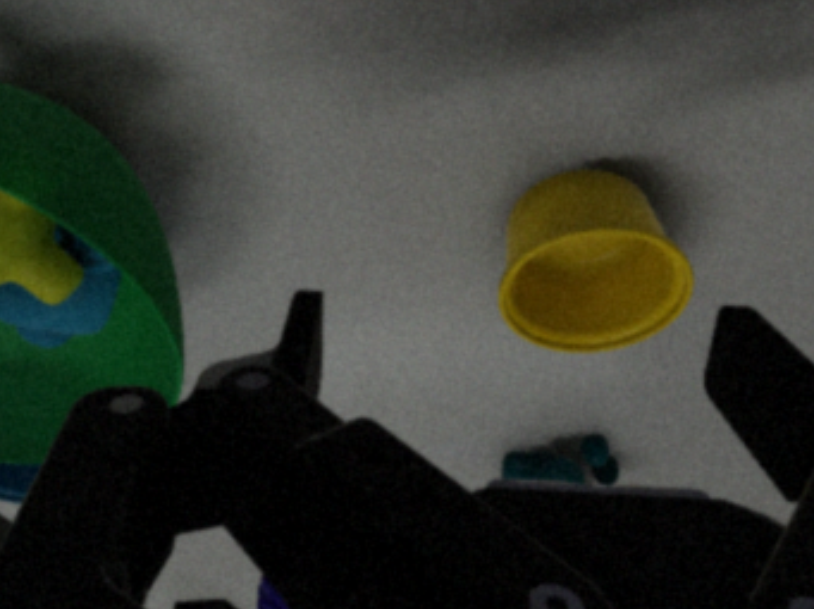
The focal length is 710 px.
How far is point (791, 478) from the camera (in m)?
0.12
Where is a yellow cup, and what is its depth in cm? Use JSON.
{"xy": [595, 299], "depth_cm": 27.5}
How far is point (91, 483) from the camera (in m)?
0.09
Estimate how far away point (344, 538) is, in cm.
9.4
